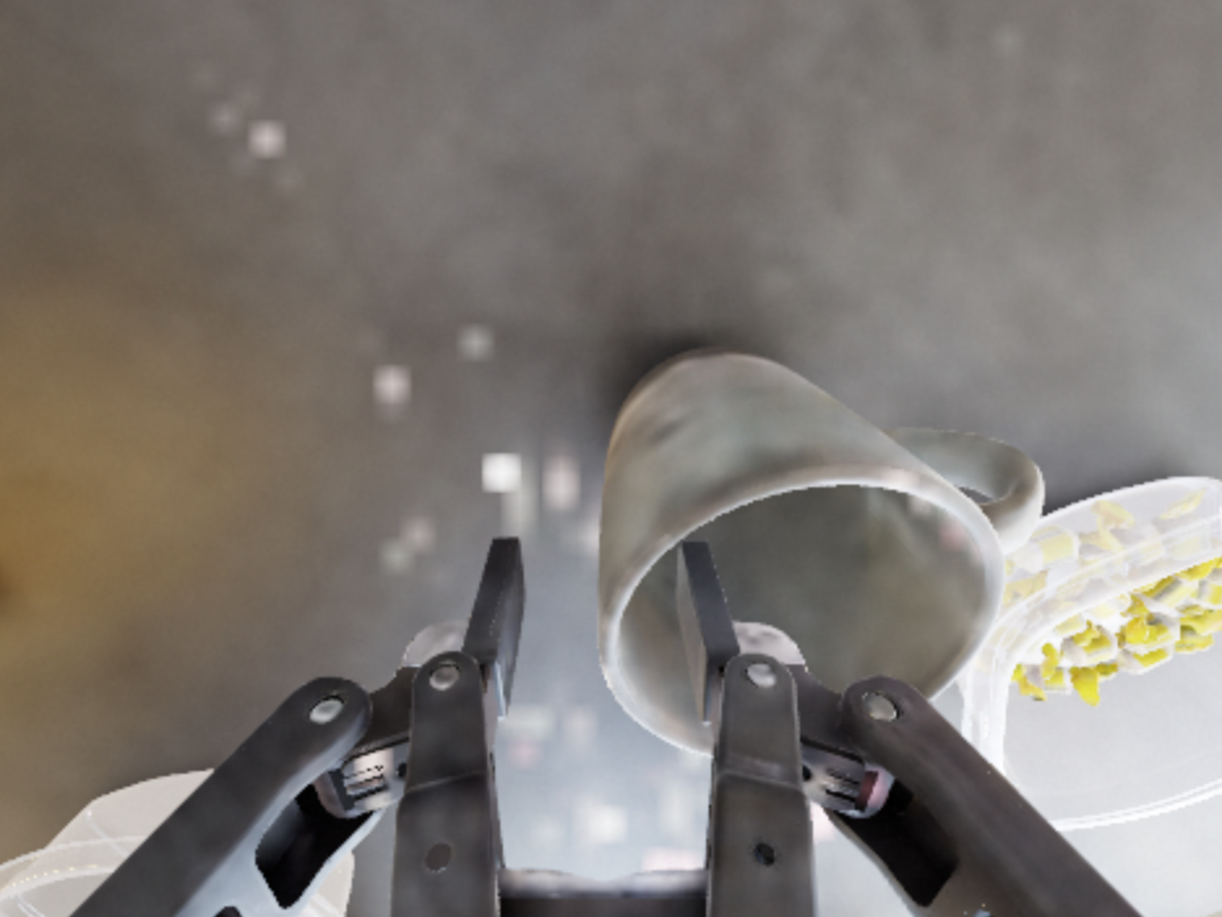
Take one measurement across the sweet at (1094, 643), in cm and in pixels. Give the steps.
True size ~ 4.5 cm
Endpoints: (1042, 661), (1125, 634)
Size in pixels = sqrt((1125 - 1042)**2 + (661 - 634)**2) = 87 px
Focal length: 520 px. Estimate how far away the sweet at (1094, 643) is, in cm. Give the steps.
Distance = focal length * true size / size in pixels = 520 * 4.5 / 87 = 26.9 cm
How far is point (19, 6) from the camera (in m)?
0.140
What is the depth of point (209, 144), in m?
0.156
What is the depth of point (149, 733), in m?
0.282
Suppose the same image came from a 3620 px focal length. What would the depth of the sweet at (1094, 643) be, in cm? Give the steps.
Distance = focal length * true size / size in pixels = 3620 * 4.5 / 87 = 187.2 cm
